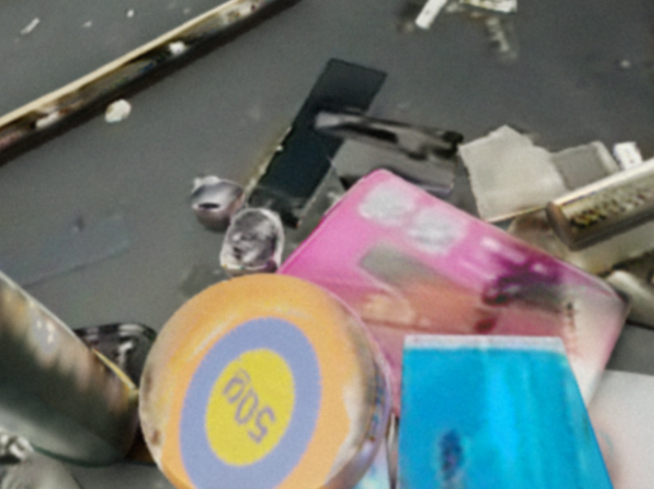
Q1. How far from the long thin stick at (62, 100) is the round orange container at (272, 349), in cm? Answer in JSON.
A1. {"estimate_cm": 10.6}

Q2. what is distance of the long thin stick at (62, 100) to the camera
I need it in cm. Answer in JSON.
A2. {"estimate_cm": 18.4}

Q3. I want to know how far the spot at pixel (109, 83) is from the spot at pixel (65, 421). I need it in cm. Answer in JSON.
A3. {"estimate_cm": 10.9}

Q4. distance camera the round orange container at (272, 349)
I need it in cm. Answer in JSON.
A4. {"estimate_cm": 12.9}

